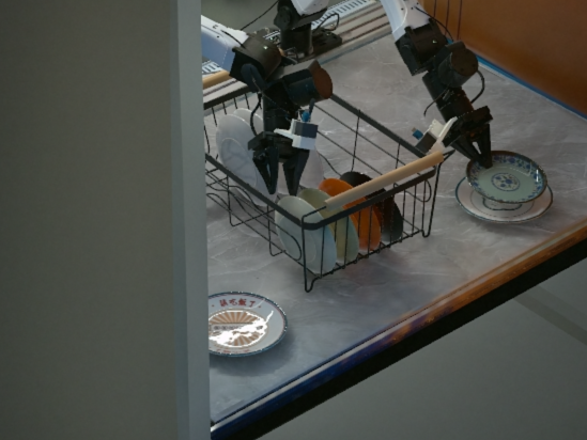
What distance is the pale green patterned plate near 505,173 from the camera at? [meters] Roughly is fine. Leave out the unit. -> 4.8
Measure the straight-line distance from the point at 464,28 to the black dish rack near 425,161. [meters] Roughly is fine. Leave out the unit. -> 0.8
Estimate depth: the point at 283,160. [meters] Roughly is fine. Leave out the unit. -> 4.5
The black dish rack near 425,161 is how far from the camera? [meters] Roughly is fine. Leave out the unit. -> 4.5
